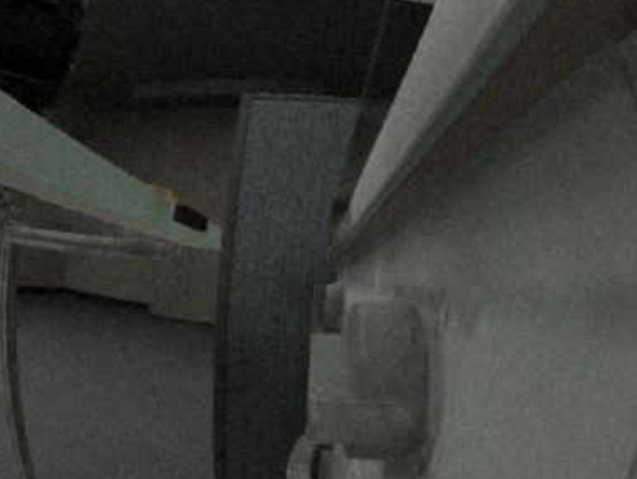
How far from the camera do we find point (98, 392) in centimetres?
114.5

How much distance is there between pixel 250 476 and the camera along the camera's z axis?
404 mm

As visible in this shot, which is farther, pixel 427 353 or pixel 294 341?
pixel 294 341

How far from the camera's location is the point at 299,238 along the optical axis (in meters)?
0.448

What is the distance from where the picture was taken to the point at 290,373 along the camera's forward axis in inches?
16.77

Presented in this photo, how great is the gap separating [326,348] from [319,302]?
0.566ft

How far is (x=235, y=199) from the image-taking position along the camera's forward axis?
45.1cm

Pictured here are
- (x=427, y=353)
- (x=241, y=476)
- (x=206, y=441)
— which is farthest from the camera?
(x=206, y=441)

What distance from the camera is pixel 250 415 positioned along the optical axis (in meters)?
0.417

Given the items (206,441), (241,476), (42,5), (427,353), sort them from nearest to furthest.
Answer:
(427,353)
(42,5)
(241,476)
(206,441)

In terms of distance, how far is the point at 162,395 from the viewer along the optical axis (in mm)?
1304

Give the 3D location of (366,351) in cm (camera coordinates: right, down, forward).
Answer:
(0.9, 2.2, 6.3)

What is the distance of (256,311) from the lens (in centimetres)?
43.6

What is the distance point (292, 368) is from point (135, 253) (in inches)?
9.97

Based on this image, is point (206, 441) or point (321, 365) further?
point (206, 441)

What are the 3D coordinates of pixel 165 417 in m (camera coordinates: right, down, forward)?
(-0.589, 0.705, 1.088)

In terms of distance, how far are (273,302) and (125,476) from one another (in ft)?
2.490

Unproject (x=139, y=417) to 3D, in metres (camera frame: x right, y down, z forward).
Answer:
(-0.679, 0.692, 1.028)

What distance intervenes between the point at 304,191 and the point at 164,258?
0.748 ft

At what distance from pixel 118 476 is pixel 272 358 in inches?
27.96

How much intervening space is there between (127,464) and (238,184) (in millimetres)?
889

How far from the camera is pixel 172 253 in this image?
0.950ft

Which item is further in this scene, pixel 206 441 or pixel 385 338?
pixel 206 441
